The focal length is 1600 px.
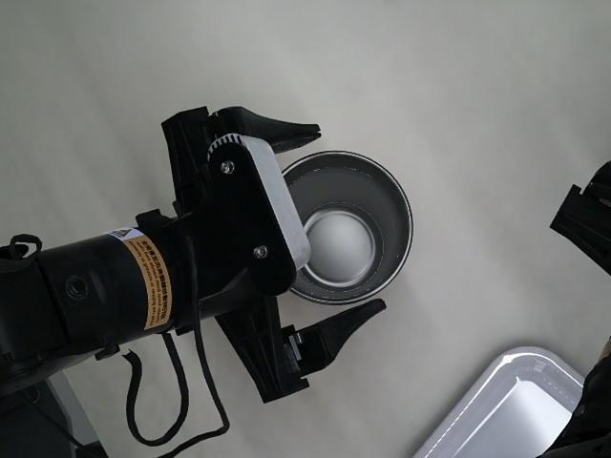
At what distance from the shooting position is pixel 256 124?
2.891 ft

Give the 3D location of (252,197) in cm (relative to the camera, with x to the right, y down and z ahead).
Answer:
(-2.6, -1.5, 78.8)

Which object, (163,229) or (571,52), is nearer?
(163,229)

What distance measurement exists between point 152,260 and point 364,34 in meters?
0.333

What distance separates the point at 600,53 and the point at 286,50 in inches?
8.29

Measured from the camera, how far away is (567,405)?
3.453 ft

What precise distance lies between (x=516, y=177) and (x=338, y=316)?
237 mm

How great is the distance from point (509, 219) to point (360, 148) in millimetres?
110

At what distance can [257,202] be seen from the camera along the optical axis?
0.787m

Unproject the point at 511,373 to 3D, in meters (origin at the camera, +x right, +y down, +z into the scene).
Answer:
(0.135, 0.095, 1.053)

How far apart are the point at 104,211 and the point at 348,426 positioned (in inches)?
8.58

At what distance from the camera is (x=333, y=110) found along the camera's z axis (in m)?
1.079

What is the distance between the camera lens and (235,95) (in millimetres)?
1082

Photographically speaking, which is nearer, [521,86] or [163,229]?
[163,229]

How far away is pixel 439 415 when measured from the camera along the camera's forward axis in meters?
1.058

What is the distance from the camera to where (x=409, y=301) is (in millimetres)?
1065

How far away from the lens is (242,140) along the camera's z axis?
79.4 centimetres

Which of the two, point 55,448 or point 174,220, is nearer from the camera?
point 174,220

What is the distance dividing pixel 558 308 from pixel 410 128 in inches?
6.10

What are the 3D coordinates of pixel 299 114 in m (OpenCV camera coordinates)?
(-0.004, -0.077, 1.079)

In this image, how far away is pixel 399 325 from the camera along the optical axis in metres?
1.064
